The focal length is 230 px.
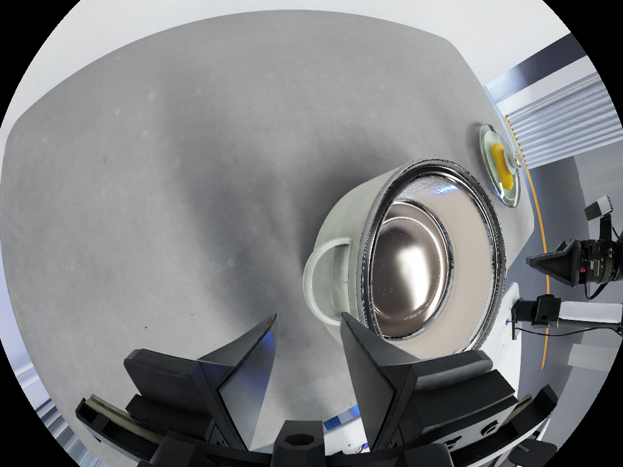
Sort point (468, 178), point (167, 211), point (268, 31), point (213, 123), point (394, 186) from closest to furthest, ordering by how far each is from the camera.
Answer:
point (394, 186)
point (468, 178)
point (167, 211)
point (213, 123)
point (268, 31)

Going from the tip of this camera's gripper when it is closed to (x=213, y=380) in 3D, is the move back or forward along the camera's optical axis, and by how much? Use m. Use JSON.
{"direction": "back", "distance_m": 0.070}

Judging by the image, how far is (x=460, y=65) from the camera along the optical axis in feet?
1.619

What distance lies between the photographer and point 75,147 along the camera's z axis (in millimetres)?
199

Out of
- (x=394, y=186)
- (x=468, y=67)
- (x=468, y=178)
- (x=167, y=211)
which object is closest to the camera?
(x=394, y=186)

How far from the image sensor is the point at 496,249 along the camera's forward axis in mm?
229

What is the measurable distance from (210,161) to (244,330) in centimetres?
22.0

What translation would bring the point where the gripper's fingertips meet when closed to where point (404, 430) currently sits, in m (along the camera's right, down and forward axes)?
(0.025, 0.001, -0.082)

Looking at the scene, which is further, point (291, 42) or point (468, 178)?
point (291, 42)

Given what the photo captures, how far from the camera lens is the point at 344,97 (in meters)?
0.332

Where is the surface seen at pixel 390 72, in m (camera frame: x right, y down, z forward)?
(0.169, -0.344, 0.377)

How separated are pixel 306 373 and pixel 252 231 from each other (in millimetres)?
207

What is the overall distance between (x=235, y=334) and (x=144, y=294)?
12.8cm

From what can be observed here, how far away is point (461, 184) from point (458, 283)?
0.494ft

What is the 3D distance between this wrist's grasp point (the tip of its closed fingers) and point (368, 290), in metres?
0.066

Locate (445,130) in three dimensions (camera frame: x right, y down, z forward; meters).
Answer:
(0.294, -0.226, 0.401)

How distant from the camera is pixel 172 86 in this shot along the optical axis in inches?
10.00

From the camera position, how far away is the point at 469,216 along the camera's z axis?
247mm

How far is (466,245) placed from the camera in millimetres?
270

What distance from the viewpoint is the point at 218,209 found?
263 mm

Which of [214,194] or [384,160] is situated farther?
[384,160]

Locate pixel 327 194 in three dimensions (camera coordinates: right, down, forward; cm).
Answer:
(2.2, -5.3, 30.5)

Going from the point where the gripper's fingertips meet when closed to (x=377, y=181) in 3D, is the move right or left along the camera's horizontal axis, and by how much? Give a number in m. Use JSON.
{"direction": "right", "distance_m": 0.062}

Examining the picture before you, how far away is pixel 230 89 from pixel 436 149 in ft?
1.272

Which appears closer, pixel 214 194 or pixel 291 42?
pixel 214 194

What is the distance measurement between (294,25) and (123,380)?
69.4 centimetres

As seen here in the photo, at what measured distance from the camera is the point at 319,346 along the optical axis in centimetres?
28.1
